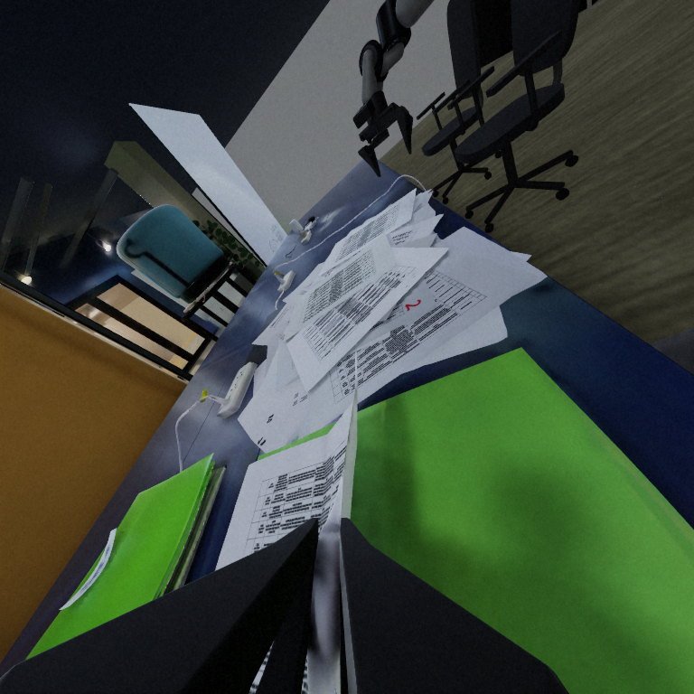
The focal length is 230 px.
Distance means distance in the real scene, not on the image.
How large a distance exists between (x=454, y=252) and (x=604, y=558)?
358mm

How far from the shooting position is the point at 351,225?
94.1cm

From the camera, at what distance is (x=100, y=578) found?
1.228ft

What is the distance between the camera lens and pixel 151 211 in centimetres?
122.7

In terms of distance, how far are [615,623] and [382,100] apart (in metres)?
0.839

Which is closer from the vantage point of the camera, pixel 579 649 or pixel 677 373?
pixel 579 649

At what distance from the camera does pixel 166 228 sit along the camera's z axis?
4.116ft

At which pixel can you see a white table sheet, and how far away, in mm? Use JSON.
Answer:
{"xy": [399, 212], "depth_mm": 628}

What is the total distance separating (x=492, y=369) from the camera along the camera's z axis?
210mm

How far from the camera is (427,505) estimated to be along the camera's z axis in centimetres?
17.6

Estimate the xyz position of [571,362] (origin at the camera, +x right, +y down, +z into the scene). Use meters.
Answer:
(0.176, 0.012, 0.177)

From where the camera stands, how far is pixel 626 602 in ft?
0.345

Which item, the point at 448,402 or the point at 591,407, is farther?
the point at 448,402

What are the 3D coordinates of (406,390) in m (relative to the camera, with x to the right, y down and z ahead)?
(0.068, 0.050, 0.259)

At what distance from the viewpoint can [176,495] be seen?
384mm

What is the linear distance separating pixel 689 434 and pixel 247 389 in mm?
606

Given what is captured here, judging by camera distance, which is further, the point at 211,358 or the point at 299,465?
the point at 211,358
